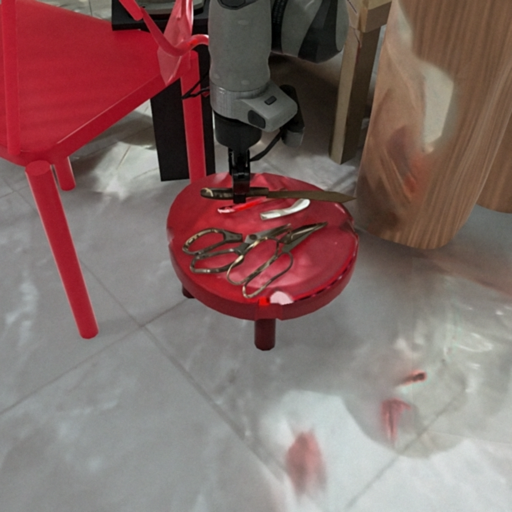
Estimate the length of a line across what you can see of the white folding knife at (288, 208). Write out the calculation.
True size: about 9.9 cm
Edges: (261, 218), (309, 201)
Size in the image = sqrt((309 - 261)^2 + (218 - 201)^2) = 51 px
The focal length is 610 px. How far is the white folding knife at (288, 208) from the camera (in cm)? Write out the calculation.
Distance from the camera = focal length * true size / size in the image = 610 * 9.9 / 51 = 118.4 cm
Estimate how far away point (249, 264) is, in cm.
104.0
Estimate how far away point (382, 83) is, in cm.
111.0
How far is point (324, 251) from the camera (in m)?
1.060
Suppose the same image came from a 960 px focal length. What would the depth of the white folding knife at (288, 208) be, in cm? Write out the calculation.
Distance from the camera = focal length * true size / size in the image = 960 * 9.9 / 51 = 186.4 cm
